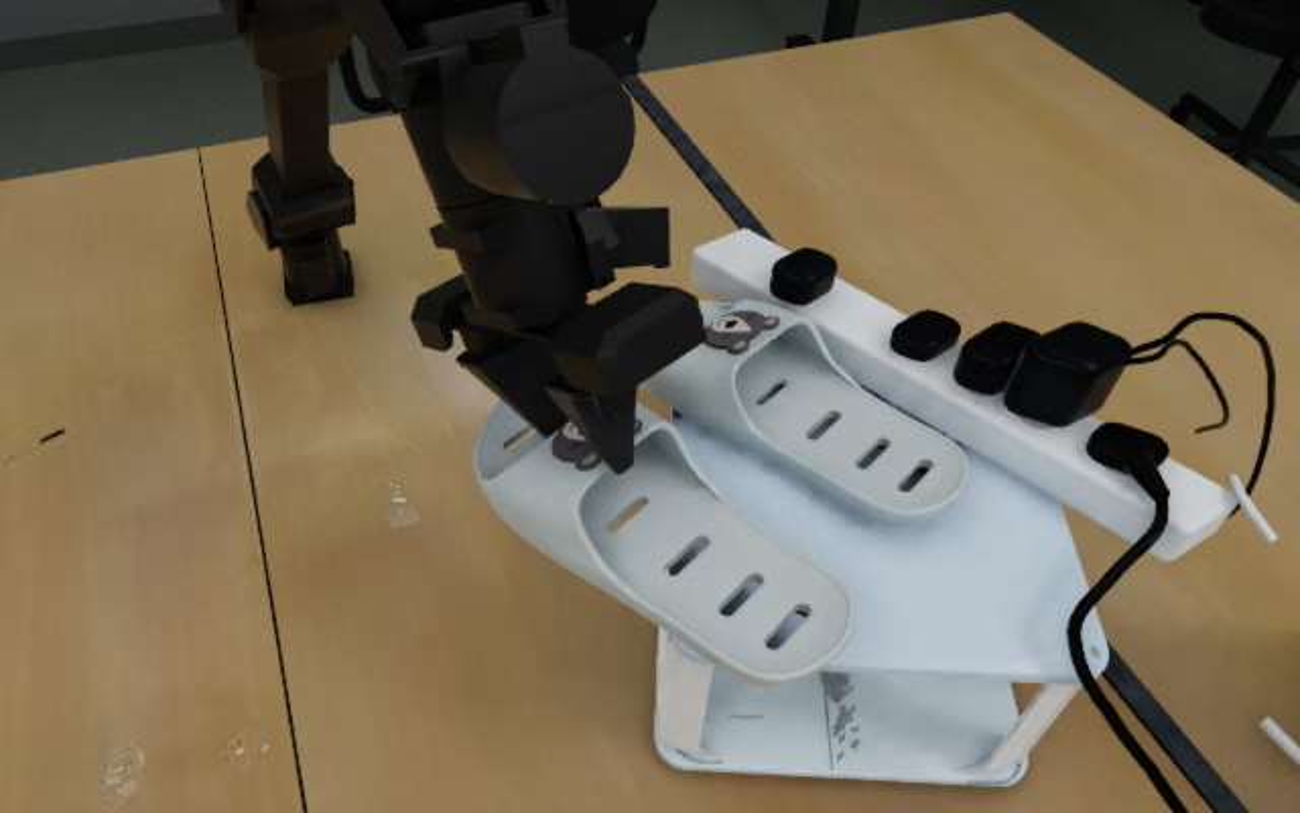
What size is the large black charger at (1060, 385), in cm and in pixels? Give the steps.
Physical size ≈ 6.5 cm
Opposite edges: (1042, 423), (1091, 325)
Apparent size = √((1091 − 1042)² + (423 − 325)²) = 110 px
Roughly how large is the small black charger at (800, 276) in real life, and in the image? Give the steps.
Physical size ≈ 4.6 cm
Opposite edges: (772, 270), (834, 283)
Apparent size = √((834 − 772)² + (283 − 270)²) = 63 px
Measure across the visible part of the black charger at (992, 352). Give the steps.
Physical size ≈ 5.0 cm
Opposite edges: (970, 389), (1011, 323)
Apparent size = √((1011 − 970)² + (389 − 323)²) = 78 px
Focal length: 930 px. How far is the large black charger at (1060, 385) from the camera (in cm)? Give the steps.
Distance from the camera = focal length × physical size ÷ apparent size = 930 × 6.5 ÷ 110 = 55.0 cm
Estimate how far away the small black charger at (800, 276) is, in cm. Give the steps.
Distance from the camera = focal length × physical size ÷ apparent size = 930 × 4.6 ÷ 63 = 67.9 cm
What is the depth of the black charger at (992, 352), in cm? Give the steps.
Distance from the camera = focal length × physical size ÷ apparent size = 930 × 5.0 ÷ 78 = 59.6 cm
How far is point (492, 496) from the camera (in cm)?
51.0
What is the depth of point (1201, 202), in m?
1.09
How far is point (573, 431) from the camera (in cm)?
50.7
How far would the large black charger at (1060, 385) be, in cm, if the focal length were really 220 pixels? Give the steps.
Distance from the camera = focal length × physical size ÷ apparent size = 220 × 6.5 ÷ 110 = 13.0 cm
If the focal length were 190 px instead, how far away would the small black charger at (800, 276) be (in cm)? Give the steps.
Distance from the camera = focal length × physical size ÷ apparent size = 190 × 4.6 ÷ 63 = 13.9 cm
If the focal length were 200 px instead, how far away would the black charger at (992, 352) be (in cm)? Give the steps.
Distance from the camera = focal length × physical size ÷ apparent size = 200 × 5.0 ÷ 78 = 12.8 cm
